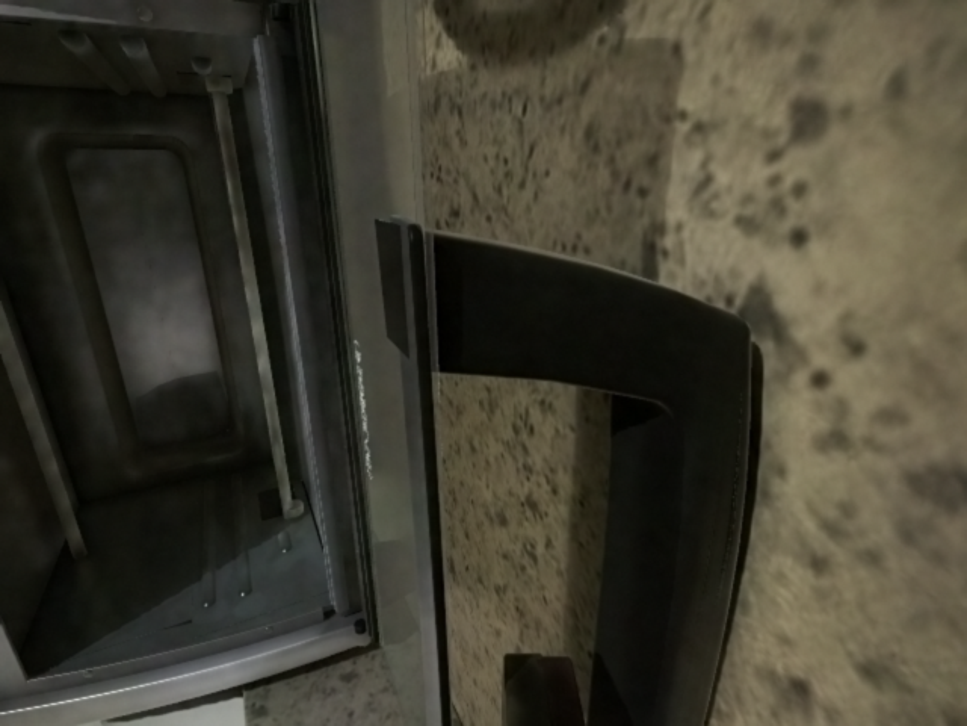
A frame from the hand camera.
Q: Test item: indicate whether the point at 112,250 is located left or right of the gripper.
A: left
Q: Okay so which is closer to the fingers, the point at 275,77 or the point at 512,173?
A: the point at 512,173
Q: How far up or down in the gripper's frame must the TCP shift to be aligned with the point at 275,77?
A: 12.6 centimetres up
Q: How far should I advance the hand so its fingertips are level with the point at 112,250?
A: approximately 29.0 centimetres
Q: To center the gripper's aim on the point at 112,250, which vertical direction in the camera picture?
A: up
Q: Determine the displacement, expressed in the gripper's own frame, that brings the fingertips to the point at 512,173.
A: 0.2 centimetres left, 9.3 centimetres up, 7.6 centimetres forward
